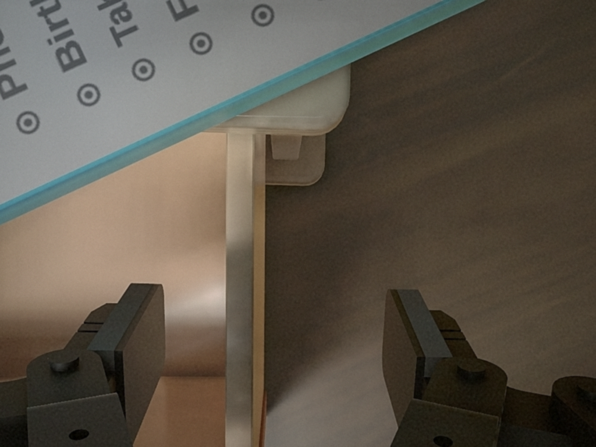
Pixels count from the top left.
Q1. nearer the camera? point (85,375) or point (539,254)
Use a full sentence.
A1. Of the two, point (85,375) and point (539,254), the one nearest the camera is point (85,375).

Q2. nearer the camera? point (327,337) or point (42,136)
Use a full sentence.
A2. Of the two, point (327,337) and point (42,136), the one nearest the camera is point (42,136).

Q3. Quick one: depth of point (574,27)? In cm, please. Use a full sentence.
A3. The depth at point (574,27) is 24.2 centimetres.

Q4. distance between point (42,136) and point (307,237)? In cm, please. Use a full sentence.
A4. Point (307,237) lies at a distance from point (42,136) of about 13.5 centimetres.

Q5. Give the depth of point (307,237) relative to the camera. In cm, please. Use a full sentence.
A5. The picture puts point (307,237) at a depth of 23.6 centimetres.

Q6. Length of the straight line joining point (574,27) and point (391,162)? In cm, please. Use a full sentence.
A6. As the crow flies, point (574,27) to point (391,162) is 8.1 centimetres.

